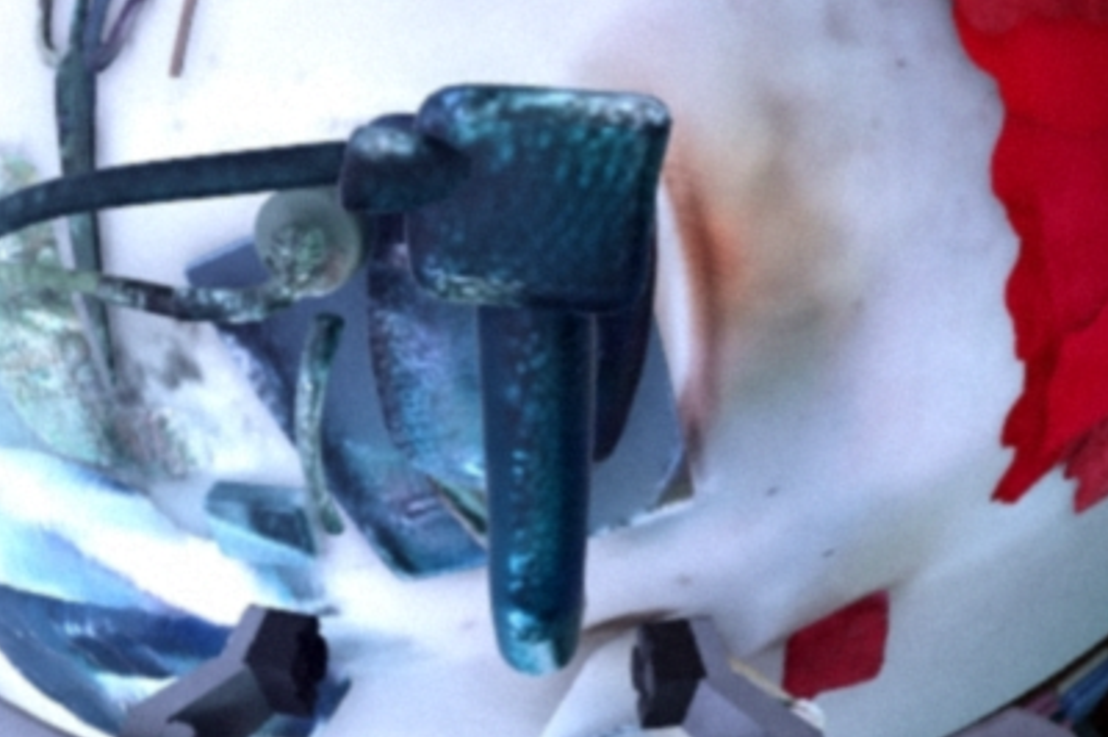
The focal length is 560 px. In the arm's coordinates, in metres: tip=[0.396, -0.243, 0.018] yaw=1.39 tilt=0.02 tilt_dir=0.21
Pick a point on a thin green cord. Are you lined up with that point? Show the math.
Thin green cord: at (18, 275)
Going straight down, the gripper lands at: (490, 412)
Error right in the picture ≈ -0.154 m
Error up in the picture ≈ 0.063 m
Picture right, in the arm's axes = (cos(yaw), sin(yaw)) = (cos(1.39), sin(1.39)) = (0.180, 0.984)
Picture up, in the arm's axes = (-sin(yaw), cos(yaw)) = (-0.984, 0.180)
Move = error right × picture right + error up × picture up = -0.154 × (0.180, 0.984) + 0.063 × (-0.984, 0.180) = (-0.090, -0.140) m
New position = tip + move = (0.396, -0.243) + (-0.090, -0.140) = (0.306, -0.383) m
Distance to move = √((-0.090)² + (-0.140)²) = 0.166 m
Lined up (within 0.02 m)? 0.166 ≥ 0.02, so no
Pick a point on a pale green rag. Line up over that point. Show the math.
Pale green rag: at (48, 342)
Going straight down, the gripper lands at: (490, 412)
Error right in the picture ≈ -0.269 m
Error up in the picture ≈ -0.004 m
Picture right, in the arm's axes = (cos(yaw), sin(yaw)) = (cos(1.39), sin(1.39)) = (0.180, 0.984)
Picture up, in the arm's axes = (-sin(yaw), cos(yaw)) = (-0.984, 0.180)
Move = error right × picture right + error up × picture up = -0.269 × (0.180, 0.984) + (-0.004) × (-0.984, 0.180) = (-0.044, -0.265) m
New position = tip + move = (0.396, -0.243) + (-0.044, -0.265) = (0.352, -0.508) m
Distance to move = √((-0.044)² + (-0.265)²) = 0.269 m
Lined up before the move (within 0.02 m)? 0.269 ≥ 0.02, so no
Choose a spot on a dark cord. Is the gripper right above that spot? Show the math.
Dark cord: at (170, 178)
Going straight down, the gripper lands at: (490, 412)
Error right in the picture ≈ -0.061 m
Error up in the picture ≈ 0.090 m
Picture right, in the arm's axes = (cos(yaw), sin(yaw)) = (cos(1.39), sin(1.39)) = (0.180, 0.984)
Picture up, in the arm's axes = (-sin(yaw), cos(yaw)) = (-0.984, 0.180)
Move = error right × picture right + error up × picture up = -0.061 × (0.180, 0.984) + 0.090 × (-0.984, 0.180) = (-0.100, -0.044) m
New position = tip + move = (0.396, -0.243) + (-0.100, -0.044) = (0.296, -0.287) m
Distance to move = √((-0.100)² + (-0.044)²) = 0.109 m
Lined up (within 0.02 m)? 0.109 ≥ 0.02, so no
